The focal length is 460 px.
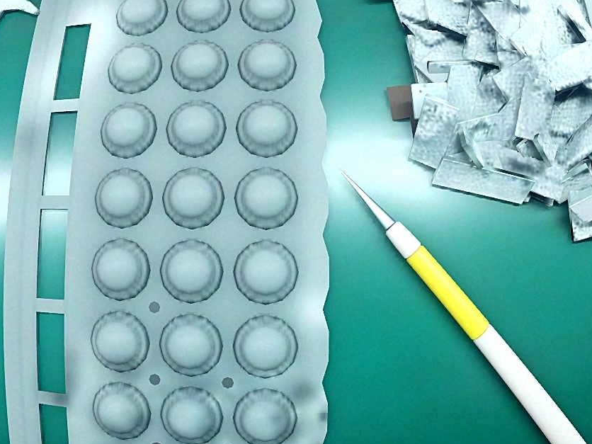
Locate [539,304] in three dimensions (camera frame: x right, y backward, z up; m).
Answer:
(0.088, -0.149, -0.030)

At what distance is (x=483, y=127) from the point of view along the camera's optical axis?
14.4 centimetres

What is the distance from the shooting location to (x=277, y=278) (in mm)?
137

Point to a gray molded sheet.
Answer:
(167,319)

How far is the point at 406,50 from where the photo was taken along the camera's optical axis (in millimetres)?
158

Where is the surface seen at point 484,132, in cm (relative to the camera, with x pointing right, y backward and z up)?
(6.4, -14.5, 3.0)

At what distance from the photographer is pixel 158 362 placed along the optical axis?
136 mm

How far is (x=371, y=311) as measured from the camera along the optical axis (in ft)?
0.474

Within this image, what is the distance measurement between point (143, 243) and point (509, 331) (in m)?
0.127

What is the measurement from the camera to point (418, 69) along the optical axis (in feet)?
0.491

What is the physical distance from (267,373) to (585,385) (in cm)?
12.2

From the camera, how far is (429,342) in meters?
0.144

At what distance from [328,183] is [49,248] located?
96 mm

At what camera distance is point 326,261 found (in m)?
0.144

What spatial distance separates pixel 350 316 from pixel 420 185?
50 millimetres
